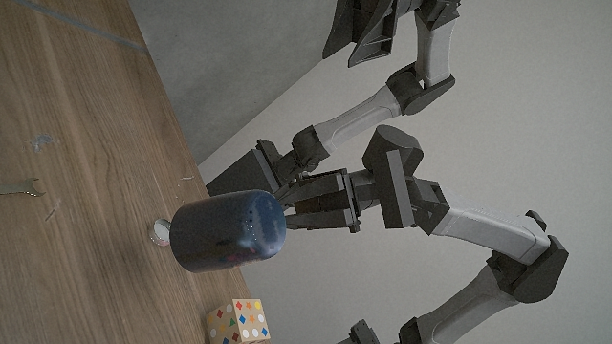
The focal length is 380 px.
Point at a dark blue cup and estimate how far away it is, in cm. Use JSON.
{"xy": [214, 220], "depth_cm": 37.9}
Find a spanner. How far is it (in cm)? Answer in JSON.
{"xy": [23, 185], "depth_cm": 42.8}
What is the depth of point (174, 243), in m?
0.401
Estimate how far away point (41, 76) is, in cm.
53.9
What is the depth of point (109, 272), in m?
0.454
